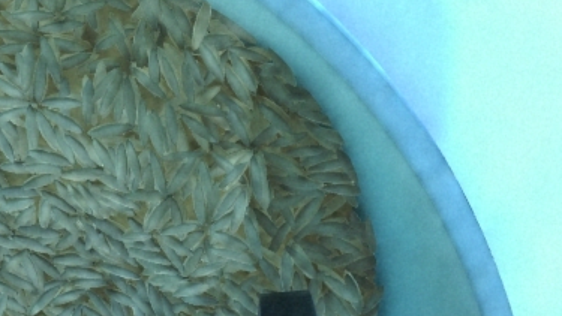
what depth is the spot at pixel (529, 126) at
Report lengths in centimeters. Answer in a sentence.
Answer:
The z-distance from the camera to the spot at pixel (529, 126) is 20.6 centimeters.
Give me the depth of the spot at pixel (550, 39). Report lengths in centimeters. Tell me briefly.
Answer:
The spot at pixel (550, 39) sits 20.1 centimeters from the camera.
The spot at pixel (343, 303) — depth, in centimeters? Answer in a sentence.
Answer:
Judging by eye, the spot at pixel (343, 303) is 19.6 centimeters from the camera.
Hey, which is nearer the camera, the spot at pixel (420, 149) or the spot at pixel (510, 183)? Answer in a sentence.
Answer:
Of the spot at pixel (420, 149) and the spot at pixel (510, 183), the camera is closer to the spot at pixel (420, 149).
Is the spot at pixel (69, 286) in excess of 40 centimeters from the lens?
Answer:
No.
